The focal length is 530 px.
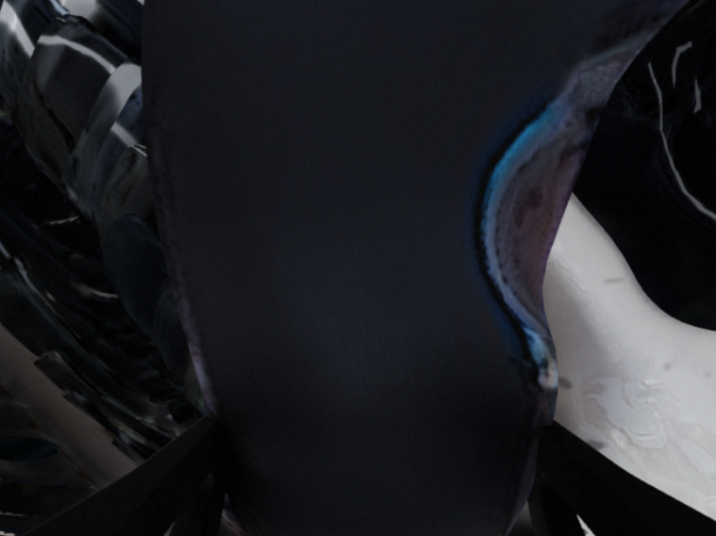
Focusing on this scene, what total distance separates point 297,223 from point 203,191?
0.71 inches

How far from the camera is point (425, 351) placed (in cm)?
11.0

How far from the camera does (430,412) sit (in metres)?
0.112

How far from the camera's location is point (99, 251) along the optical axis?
0.222 meters

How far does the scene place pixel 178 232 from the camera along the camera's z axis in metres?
0.099

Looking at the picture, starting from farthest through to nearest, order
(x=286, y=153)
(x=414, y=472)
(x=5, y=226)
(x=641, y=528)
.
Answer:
(x=5, y=226), (x=414, y=472), (x=286, y=153), (x=641, y=528)

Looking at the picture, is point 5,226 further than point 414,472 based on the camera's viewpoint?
Yes

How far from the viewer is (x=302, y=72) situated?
0.087 meters

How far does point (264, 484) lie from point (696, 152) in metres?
0.174

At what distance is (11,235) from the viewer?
0.722 ft

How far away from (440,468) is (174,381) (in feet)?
0.474

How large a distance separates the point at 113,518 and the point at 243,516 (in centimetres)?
4.9

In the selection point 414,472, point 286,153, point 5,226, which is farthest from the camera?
point 5,226

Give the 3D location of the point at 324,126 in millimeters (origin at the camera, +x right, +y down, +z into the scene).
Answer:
(-6, -25, 92)

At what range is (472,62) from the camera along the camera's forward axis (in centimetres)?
8.7

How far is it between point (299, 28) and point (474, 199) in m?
0.043

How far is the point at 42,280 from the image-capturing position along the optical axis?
0.233 meters

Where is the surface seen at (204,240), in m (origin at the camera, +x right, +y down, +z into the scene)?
(-0.029, -0.005, 0.101)

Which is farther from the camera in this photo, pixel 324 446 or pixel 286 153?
pixel 324 446

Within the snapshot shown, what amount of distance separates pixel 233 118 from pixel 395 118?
28 mm

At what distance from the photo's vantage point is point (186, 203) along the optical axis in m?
0.097

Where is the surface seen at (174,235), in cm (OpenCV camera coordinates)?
(-3.4, -0.6, 10.0)

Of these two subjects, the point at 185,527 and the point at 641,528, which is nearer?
the point at 641,528
